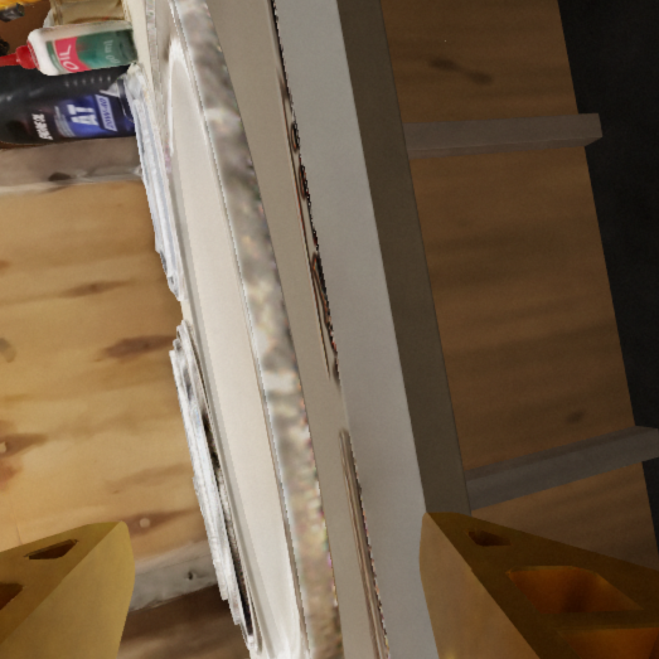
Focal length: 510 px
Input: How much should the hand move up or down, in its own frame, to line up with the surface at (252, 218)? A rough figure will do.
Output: Go 5 cm up.
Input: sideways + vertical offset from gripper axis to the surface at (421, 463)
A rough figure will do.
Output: Move the gripper 7 cm right and 9 cm down.
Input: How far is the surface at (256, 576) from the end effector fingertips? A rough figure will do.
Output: The gap is 18 cm.
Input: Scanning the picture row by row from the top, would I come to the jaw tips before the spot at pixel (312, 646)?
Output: Yes.
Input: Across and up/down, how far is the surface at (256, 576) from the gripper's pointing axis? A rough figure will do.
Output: Move 2 cm left and 14 cm down.
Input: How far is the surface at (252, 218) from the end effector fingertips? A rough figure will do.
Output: The gap is 5 cm.
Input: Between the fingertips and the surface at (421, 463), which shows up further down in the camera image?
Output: The fingertips are further down in the camera image.
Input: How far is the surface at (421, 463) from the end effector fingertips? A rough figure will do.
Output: The gap is 18 cm.
